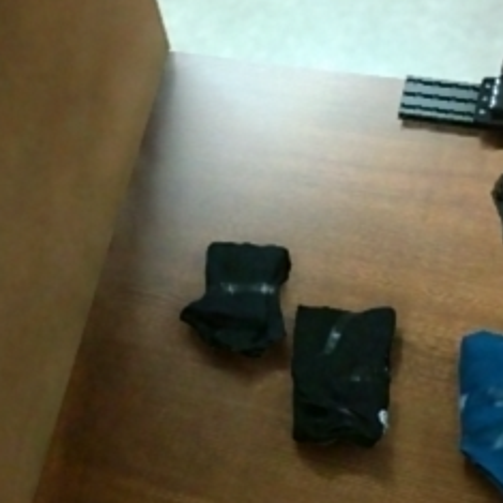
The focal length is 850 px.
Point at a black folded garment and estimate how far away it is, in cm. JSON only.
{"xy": [337, 352], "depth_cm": 112.6}
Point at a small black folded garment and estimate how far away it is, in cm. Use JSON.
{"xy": [240, 279], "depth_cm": 118.0}
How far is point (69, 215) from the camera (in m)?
1.096
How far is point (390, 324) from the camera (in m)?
1.113
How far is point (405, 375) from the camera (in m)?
1.130
